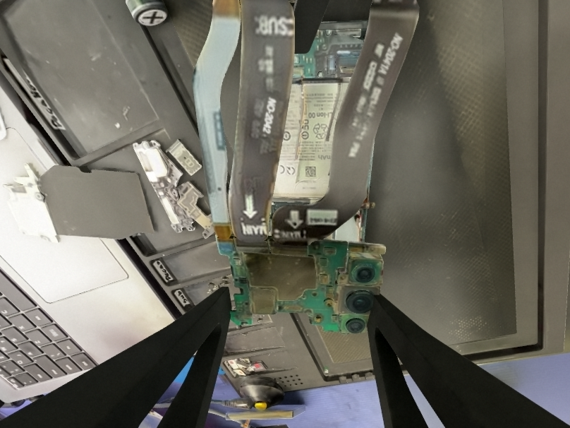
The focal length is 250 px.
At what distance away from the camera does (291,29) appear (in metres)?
0.067

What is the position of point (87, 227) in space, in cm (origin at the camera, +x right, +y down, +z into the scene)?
(-14.2, 1.2, 19.8)

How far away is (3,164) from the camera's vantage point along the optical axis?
0.618 feet

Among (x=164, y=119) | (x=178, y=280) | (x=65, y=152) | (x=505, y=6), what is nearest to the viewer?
(x=505, y=6)

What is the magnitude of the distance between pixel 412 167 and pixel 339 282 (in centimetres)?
9.5

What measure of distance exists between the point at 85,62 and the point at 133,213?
9.0 centimetres

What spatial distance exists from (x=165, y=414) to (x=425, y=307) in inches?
7.16

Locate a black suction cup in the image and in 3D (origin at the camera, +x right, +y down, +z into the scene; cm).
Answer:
(259,393), at (-2.3, 17.3, 23.3)

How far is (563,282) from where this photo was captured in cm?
15.2

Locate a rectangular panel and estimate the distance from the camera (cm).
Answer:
(290, 414), 21.8 cm

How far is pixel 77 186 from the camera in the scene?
0.188 metres

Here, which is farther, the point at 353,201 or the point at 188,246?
the point at 188,246

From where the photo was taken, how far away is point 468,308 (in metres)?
0.178

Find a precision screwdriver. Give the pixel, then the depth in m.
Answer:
(149, 2), 0.132 m

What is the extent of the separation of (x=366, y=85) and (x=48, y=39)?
186 mm

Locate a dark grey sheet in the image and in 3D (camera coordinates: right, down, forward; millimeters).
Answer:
(99, 198), at (-126, -9, 190)

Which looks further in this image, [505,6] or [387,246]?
[387,246]

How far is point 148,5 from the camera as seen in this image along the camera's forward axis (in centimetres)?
13.2

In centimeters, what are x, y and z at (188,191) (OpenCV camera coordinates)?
(-6.1, -1.3, 17.4)

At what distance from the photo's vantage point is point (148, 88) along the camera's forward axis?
158 mm

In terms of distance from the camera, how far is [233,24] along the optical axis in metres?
0.068
